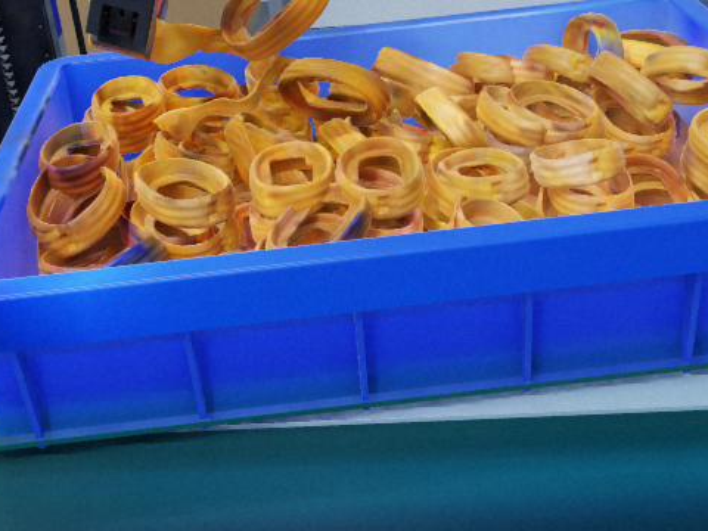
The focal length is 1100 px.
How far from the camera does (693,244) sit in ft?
2.105

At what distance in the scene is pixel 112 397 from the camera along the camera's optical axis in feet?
2.221

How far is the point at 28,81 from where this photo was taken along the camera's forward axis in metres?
1.539

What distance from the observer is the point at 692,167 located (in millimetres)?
816

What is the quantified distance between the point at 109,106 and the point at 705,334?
0.534 meters

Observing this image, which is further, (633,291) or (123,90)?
(123,90)

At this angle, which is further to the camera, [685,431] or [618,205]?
[618,205]

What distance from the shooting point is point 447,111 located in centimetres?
86.3

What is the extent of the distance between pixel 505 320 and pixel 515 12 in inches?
16.92

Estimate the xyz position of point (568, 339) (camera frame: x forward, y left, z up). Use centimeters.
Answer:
(68.7, -13.4, -4.6)

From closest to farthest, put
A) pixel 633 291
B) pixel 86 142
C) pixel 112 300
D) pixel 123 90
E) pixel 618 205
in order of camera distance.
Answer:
1. pixel 112 300
2. pixel 633 291
3. pixel 618 205
4. pixel 86 142
5. pixel 123 90

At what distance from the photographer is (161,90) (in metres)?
0.937

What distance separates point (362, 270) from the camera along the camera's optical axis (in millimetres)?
630

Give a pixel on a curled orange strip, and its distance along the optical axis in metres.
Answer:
(165, 47), 0.794 metres

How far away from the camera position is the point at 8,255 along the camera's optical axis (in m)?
0.737

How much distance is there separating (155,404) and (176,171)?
0.201 meters

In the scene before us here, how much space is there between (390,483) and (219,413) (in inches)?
4.76

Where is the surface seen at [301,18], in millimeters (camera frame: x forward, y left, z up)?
(752, 36, 170)
